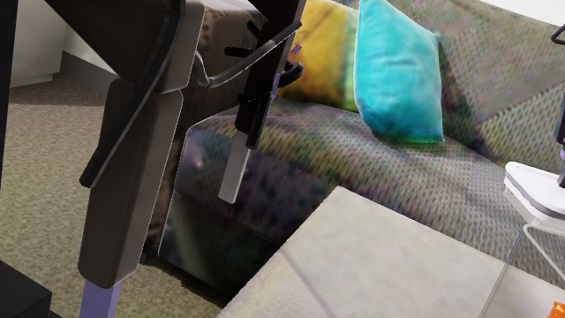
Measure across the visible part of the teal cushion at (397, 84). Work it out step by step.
Physical size ≈ 28.5 cm
Endpoints: (394, 7), (400, 140)
Apparent size = √((400 − 394)² + (140 − 7)²) = 133 px
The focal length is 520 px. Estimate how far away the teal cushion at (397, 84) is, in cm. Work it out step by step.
Distance from the camera = focal length × physical size ÷ apparent size = 520 × 28.5 ÷ 133 = 111.4 cm
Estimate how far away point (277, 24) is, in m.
0.426
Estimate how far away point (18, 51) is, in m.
1.764
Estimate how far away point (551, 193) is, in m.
0.559
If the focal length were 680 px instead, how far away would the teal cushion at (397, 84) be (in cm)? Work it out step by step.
Distance from the camera = focal length × physical size ÷ apparent size = 680 × 28.5 ÷ 133 = 145.7 cm
